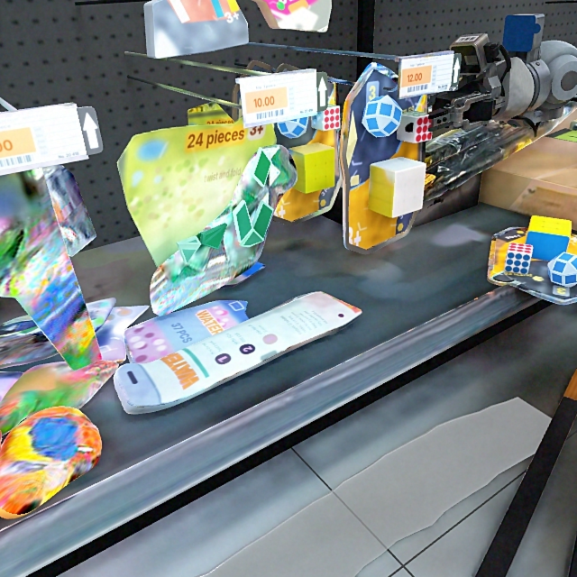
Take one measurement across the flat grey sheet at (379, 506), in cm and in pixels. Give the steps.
True size ≈ 9.1 cm
Endpoints: (357, 472), (400, 539)
Size in pixels = √((400 − 357)² + (539 − 472)²) = 80 px
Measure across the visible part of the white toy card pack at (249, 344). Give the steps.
True size ≈ 27.8 cm
Endpoints: (119, 396), (351, 305)
Size in pixels = √((351 − 119)² + (396 − 305)²) = 249 px
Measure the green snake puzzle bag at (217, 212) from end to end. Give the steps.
True size ≈ 18.9 cm
Endpoints: (196, 125), (234, 278)
Size in pixels = √((234 − 196)² + (278 − 125)²) = 158 px
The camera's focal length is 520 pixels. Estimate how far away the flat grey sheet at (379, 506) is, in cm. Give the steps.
Distance from the camera = focal length × true size / size in pixels = 520 × 9.1 / 80 = 59.1 cm
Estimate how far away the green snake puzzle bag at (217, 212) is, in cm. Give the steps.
Distance from the camera = focal length × true size / size in pixels = 520 × 18.9 / 158 = 62.2 cm
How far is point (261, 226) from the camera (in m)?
0.642
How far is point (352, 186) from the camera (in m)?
0.642
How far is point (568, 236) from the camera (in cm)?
71.9
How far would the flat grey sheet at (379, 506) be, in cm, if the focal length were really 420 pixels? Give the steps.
Distance from the camera = focal length × true size / size in pixels = 420 × 9.1 / 80 = 47.8 cm
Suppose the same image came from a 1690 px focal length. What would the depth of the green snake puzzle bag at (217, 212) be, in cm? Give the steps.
Distance from the camera = focal length × true size / size in pixels = 1690 × 18.9 / 158 = 202.2 cm
